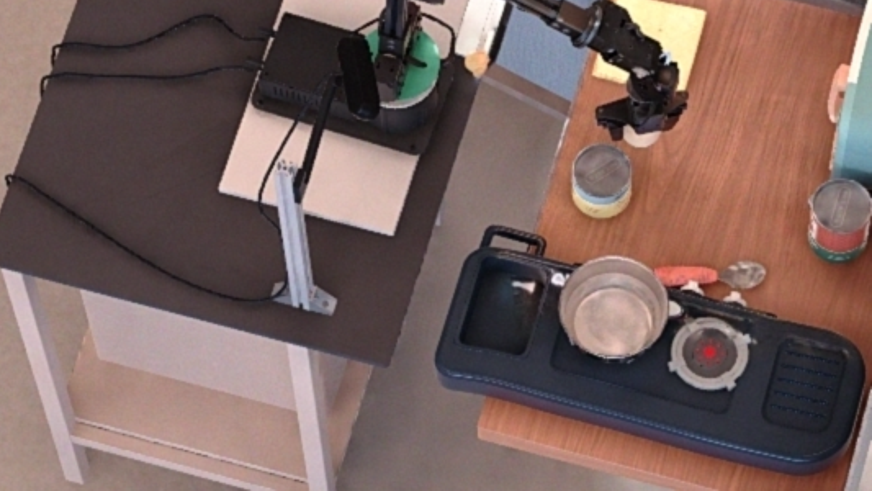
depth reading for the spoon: 14.7 ft
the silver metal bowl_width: 0.4 ft
